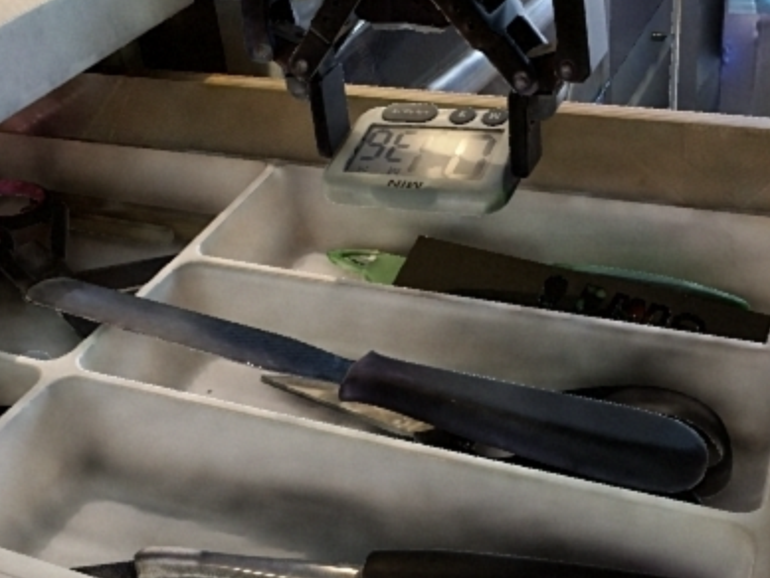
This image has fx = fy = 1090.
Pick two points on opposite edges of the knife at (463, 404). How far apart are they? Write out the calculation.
Physical size ~ 28.6 cm
Endpoints: (25, 295), (706, 465)
Size in pixels = sqrt((706 - 25)**2 + (465 - 295)**2) = 702 px
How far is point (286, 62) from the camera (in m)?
0.467
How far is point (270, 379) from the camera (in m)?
0.485
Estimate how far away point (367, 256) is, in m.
0.564
